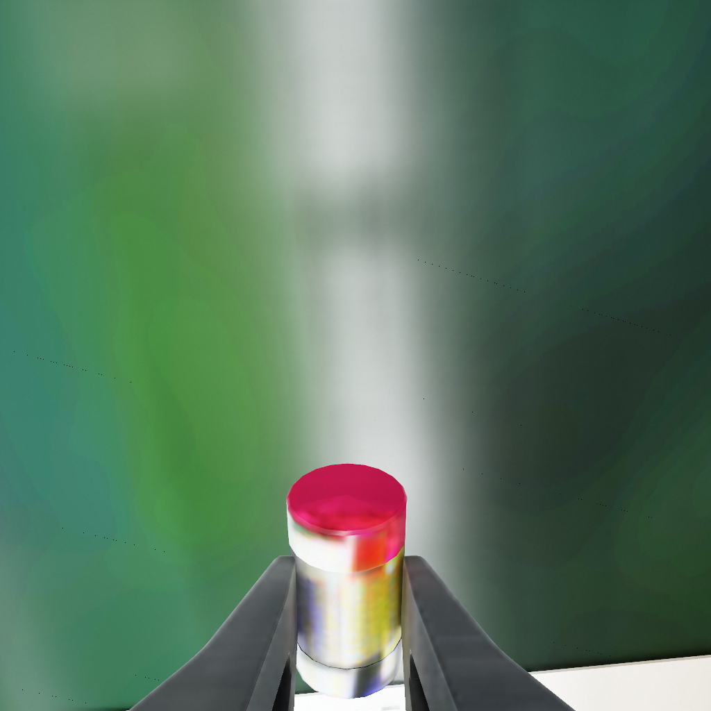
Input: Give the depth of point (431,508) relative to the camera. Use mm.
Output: Close to 190 mm.
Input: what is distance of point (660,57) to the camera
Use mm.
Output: About 145 mm.
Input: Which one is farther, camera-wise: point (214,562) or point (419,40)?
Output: Point (214,562), by depth.
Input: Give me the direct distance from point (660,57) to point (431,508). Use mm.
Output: Straight line: 119 mm.
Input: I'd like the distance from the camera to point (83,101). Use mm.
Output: About 149 mm from the camera.
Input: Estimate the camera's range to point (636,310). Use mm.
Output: Estimated at 167 mm.
